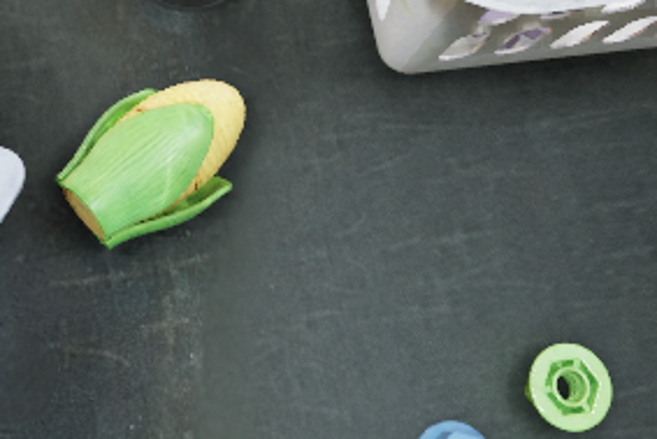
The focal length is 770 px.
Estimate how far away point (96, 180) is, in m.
0.269
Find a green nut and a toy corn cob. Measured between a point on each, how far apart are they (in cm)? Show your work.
Green nut: at (581, 400), depth ~ 30.3 cm
Toy corn cob: at (119, 186), depth ~ 27.0 cm
Difference across the image ~ 19.4 cm
Depth difference = 30.3 - 27.0 = 3.3 cm
Total distance = sqrt(difference across the image**2 + depth difference**2) = sqrt(19.4**2 + 3.3**2) = 19.7 cm
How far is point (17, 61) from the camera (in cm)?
31.7
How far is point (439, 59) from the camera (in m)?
0.317
